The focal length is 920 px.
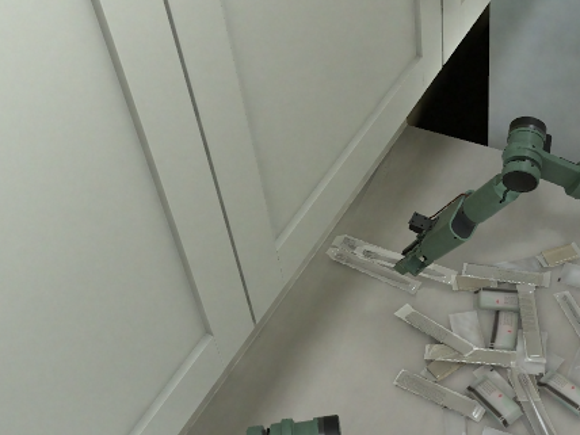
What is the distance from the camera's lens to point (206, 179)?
76.4 centimetres

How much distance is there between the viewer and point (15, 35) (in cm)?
55.4

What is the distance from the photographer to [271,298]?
0.934 metres

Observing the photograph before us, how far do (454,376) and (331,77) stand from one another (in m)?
0.758

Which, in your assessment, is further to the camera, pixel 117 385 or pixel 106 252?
pixel 117 385

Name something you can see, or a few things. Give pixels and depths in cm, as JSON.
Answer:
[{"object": "wrapped cream comb", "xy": [481, 355], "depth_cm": 152.2}, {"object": "clear wrapped white toothbrush", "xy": [365, 251], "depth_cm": 164.4}]

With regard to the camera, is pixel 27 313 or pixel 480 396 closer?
pixel 27 313

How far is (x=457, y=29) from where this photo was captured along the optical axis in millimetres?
1171

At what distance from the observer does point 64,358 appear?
0.682 m

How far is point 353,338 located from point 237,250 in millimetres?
797

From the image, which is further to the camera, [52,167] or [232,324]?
[232,324]

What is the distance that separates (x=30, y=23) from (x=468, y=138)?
6.447 ft

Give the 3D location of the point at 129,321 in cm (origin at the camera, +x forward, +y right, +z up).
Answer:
(74.1, -12.8, -8.4)

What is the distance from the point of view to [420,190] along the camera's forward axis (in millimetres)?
1829

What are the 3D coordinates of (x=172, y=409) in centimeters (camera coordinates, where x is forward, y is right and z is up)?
(82.6, -10.5, -17.3)

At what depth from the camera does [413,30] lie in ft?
3.514

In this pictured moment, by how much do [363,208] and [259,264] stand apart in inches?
37.26

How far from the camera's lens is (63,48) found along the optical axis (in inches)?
23.23
